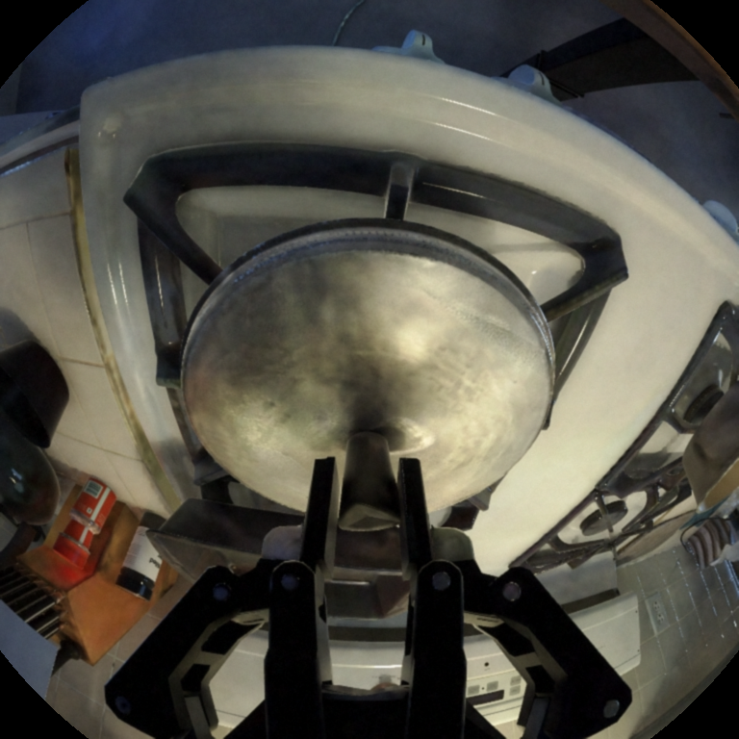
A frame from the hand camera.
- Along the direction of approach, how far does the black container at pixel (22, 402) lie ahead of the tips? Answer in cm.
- Estimated 5.4 centimeters.
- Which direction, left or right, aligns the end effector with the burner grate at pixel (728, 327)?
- Easy: right.
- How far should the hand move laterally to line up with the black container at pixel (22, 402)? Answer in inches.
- 12.9 inches left.
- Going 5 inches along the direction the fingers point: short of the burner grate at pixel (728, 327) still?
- no
